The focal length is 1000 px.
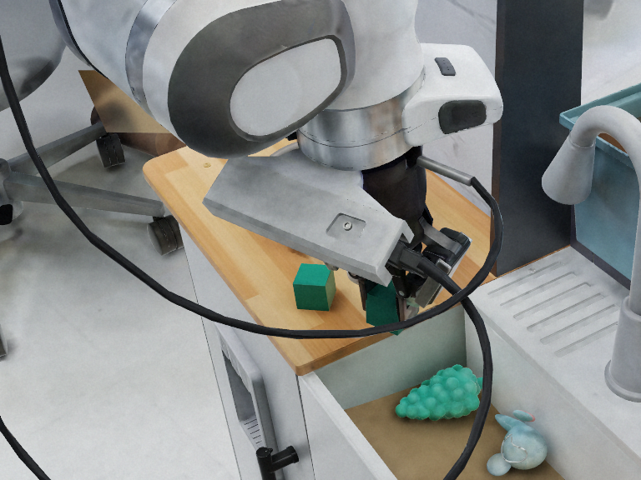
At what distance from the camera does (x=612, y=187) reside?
2.473ft

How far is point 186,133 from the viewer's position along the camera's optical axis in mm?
519

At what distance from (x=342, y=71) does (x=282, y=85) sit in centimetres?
3.9

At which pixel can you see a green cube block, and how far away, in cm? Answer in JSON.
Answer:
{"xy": [318, 287], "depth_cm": 86.1}

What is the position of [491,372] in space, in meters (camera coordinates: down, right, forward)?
(0.072, 0.092, 0.542)

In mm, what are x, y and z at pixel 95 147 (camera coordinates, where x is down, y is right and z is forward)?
(-217, -525, 2339)

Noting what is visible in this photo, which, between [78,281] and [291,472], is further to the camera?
[78,281]

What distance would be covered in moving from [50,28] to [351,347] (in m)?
1.116

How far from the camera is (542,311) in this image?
2.771 ft

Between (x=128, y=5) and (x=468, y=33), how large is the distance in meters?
0.418

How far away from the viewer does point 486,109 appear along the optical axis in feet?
2.027

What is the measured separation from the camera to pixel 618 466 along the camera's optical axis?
0.745 metres

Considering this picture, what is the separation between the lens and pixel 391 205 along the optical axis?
65.1 cm

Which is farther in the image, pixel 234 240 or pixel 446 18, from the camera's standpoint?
pixel 234 240

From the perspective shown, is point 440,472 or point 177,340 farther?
point 177,340

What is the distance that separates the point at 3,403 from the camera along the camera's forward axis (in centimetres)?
167.2

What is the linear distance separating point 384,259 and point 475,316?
60 mm

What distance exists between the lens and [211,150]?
20.89 inches

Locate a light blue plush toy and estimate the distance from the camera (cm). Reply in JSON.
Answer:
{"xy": [521, 437], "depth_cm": 83.3}
